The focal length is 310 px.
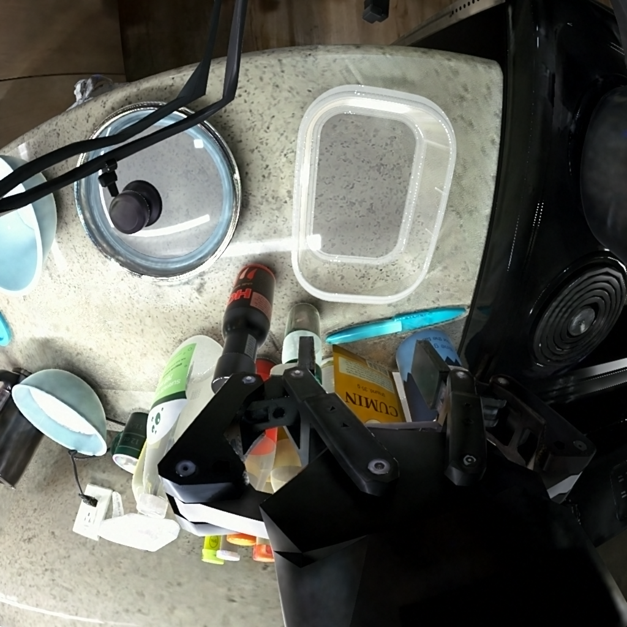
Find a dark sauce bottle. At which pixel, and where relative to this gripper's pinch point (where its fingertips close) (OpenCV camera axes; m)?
(259, 296), offset (-0.079, -0.037, 0.127)

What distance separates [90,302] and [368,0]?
1.542ft

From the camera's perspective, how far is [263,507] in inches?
2.62

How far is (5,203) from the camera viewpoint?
0.212 feet

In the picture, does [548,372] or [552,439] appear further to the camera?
[548,372]

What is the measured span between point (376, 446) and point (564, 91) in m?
0.34

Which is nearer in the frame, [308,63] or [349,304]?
[308,63]

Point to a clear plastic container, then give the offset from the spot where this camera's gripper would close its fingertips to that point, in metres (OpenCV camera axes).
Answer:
(346,167), offset (0.004, -0.160, 0.106)

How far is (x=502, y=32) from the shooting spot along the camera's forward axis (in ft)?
0.59

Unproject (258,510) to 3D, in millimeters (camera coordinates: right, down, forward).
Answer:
(-14, 51, 69)

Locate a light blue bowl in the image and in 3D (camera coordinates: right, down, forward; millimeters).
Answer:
(88, 444), at (-469, 274, 499)

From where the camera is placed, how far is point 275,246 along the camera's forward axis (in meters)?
0.33

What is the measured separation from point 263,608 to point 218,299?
18.51 inches

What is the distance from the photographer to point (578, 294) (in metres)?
0.30

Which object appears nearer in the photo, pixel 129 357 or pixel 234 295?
pixel 234 295

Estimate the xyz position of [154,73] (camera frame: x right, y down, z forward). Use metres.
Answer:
(-0.576, -0.872, 0.804)

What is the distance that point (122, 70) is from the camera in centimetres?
69.1

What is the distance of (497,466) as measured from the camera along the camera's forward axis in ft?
0.24

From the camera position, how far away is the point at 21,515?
0.38 m

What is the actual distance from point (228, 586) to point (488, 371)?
0.52 metres
